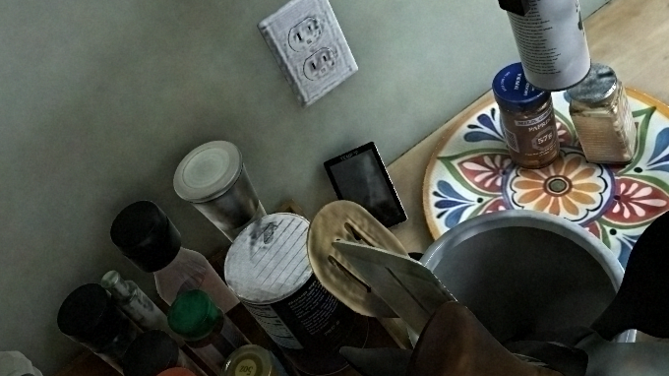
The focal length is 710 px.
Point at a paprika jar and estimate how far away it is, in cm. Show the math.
Location: (531, 118)
Opposite edges: (502, 122), (553, 108)
Size in pixels = sqrt((553 - 502)**2 + (122 - 108)**2) = 53 px
True size ~ 4.9 cm
Depth = focal length * true size / size in pixels = 710 * 4.9 / 53 = 65.6 cm
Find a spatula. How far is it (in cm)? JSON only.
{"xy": [412, 290], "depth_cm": 39.8}
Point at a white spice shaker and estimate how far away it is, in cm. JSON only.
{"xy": [555, 31], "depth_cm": 50.8}
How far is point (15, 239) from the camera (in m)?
0.63
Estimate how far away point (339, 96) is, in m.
0.73
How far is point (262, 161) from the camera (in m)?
0.72
